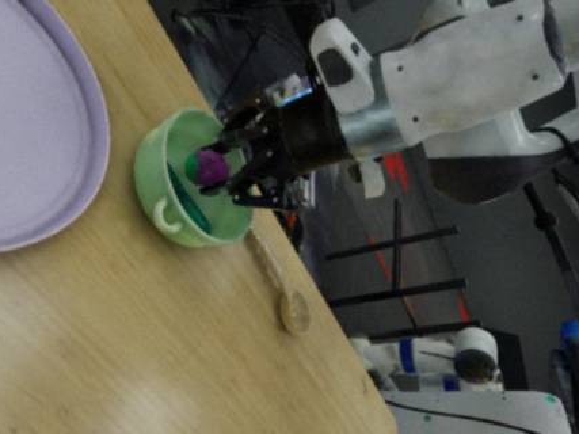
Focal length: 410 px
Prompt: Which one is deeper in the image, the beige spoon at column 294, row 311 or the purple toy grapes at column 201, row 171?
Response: the beige spoon

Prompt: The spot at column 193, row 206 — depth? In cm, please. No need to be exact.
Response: 45 cm

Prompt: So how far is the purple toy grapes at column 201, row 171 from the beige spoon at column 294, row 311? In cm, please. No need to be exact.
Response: 30 cm

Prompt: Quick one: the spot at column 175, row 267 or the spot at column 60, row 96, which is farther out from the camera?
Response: the spot at column 175, row 267

